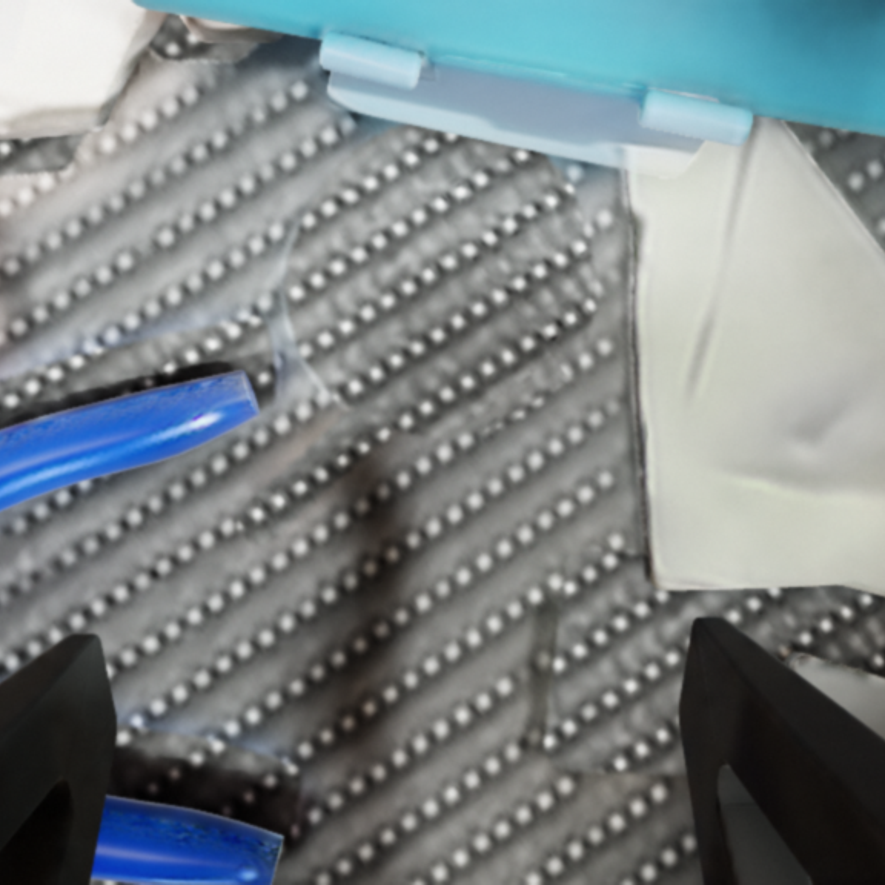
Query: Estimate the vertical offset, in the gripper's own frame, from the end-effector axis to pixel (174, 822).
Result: Down by 0.052 meters
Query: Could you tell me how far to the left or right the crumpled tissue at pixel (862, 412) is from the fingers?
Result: Right by 0.076 meters
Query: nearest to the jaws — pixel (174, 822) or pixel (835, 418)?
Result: Pixel (174, 822)
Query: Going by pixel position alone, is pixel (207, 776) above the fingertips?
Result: No
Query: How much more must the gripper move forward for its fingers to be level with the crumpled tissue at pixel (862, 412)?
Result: Approx. 0.069 meters
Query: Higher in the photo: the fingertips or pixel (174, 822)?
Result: The fingertips
